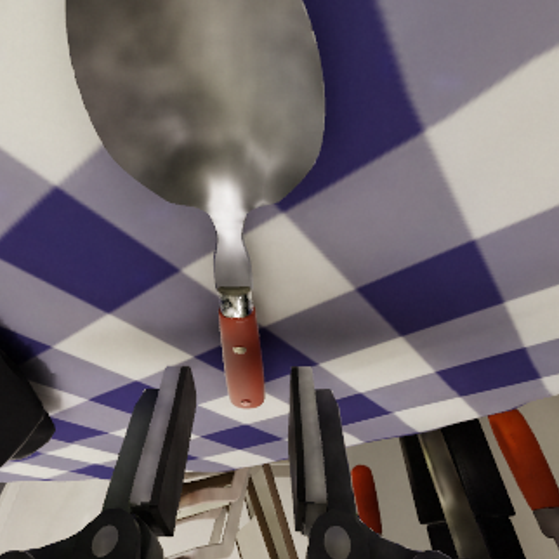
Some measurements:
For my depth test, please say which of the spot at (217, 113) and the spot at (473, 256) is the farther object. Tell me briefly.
the spot at (473, 256)
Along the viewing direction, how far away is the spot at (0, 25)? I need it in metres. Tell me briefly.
0.056 m or so.
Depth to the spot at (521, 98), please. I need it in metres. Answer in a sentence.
It's about 0.071 m away.
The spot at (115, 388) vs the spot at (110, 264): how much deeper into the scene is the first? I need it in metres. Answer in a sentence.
My estimate is 0.076 m.
